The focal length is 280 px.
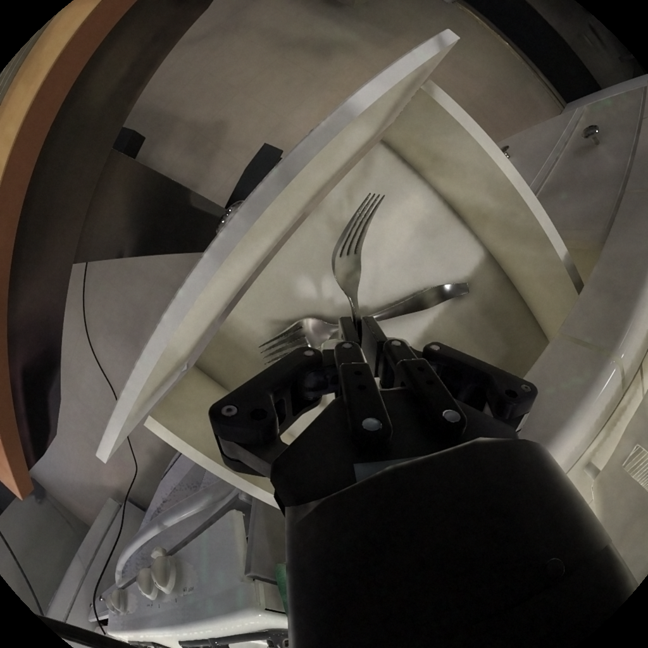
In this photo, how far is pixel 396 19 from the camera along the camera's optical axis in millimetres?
700

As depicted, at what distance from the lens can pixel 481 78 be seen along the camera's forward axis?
2.594 ft

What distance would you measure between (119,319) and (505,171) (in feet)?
4.157

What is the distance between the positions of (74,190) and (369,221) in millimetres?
252

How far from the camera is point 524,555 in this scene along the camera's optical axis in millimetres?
21

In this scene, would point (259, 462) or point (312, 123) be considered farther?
point (312, 123)

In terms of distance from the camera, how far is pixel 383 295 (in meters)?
0.256

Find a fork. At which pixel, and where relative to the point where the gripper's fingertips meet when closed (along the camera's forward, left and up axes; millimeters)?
(340, 260), offset (-22, 11, 40)

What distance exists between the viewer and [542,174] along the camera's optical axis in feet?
0.880

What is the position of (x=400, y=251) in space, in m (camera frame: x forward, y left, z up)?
(0.247, -0.071, 0.066)

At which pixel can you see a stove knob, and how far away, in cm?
[160,571], 20.2 cm

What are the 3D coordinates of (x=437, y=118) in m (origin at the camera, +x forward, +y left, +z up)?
(0.143, -0.076, 0.138)

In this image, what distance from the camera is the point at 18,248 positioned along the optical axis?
4.69 inches

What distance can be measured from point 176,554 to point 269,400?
0.343 meters

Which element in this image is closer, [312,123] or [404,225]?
[404,225]

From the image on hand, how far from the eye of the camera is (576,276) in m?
0.163

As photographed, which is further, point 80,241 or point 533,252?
point 80,241

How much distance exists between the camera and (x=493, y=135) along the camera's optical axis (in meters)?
0.869

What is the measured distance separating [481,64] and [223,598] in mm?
1779
